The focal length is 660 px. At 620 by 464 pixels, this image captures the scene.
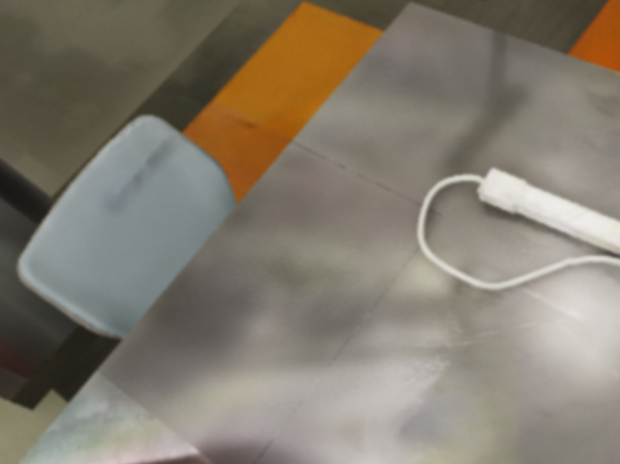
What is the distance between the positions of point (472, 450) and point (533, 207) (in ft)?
1.245

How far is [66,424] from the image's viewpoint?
1132 millimetres

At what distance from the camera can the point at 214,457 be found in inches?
39.10

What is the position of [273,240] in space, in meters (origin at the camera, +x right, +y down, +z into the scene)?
(-0.050, 0.022, 1.178)

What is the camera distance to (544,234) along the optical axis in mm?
979

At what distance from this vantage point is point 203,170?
1663 mm

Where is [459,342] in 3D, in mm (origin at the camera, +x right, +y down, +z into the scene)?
(222, 163, 936)

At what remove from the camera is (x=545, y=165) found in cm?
104.7

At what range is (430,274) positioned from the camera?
1019 mm

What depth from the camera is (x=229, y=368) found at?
1070 mm

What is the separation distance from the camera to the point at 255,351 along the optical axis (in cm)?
106.8

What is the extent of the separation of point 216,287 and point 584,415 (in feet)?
2.102

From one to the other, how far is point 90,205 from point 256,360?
654mm

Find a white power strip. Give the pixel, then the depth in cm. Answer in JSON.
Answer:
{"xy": [494, 187], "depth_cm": 101.8}
